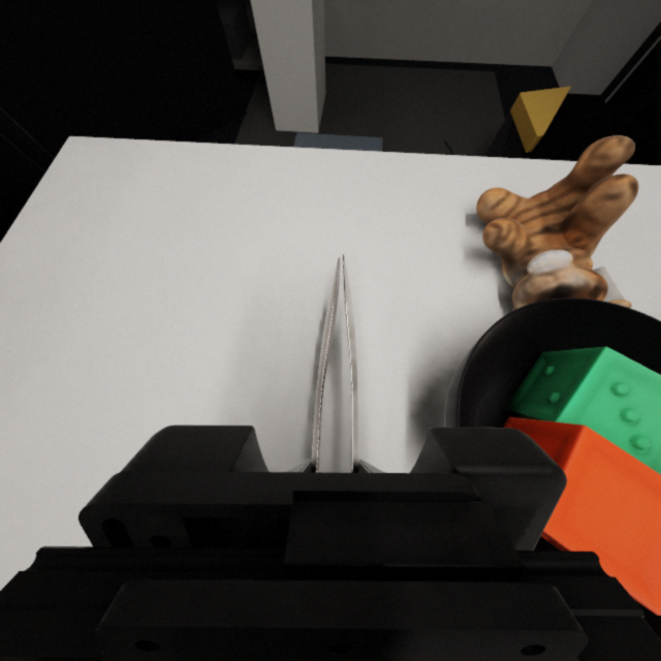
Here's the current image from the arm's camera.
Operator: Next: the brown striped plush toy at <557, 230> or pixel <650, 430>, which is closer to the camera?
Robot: pixel <650, 430>
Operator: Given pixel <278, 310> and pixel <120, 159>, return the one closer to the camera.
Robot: pixel <278, 310>
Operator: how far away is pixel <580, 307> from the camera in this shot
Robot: approx. 15.9 cm
